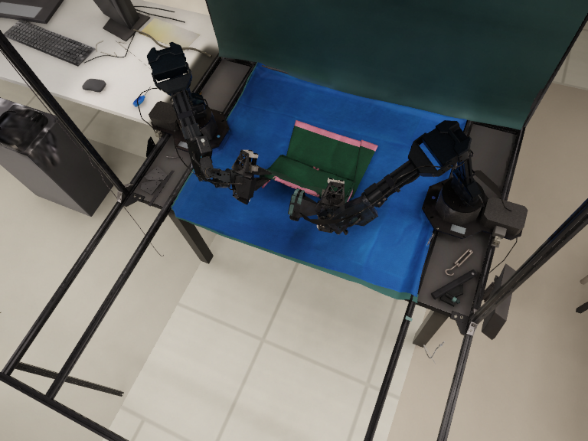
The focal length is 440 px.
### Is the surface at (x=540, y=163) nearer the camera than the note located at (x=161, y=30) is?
No.

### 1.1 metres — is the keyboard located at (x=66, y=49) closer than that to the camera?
No.

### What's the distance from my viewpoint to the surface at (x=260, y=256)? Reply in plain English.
Roughly 2.21 metres.

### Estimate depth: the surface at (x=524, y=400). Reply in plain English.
The camera is 1.80 metres from the surface at (x=524, y=400).

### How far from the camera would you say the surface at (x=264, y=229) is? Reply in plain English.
1.45 metres from the camera.

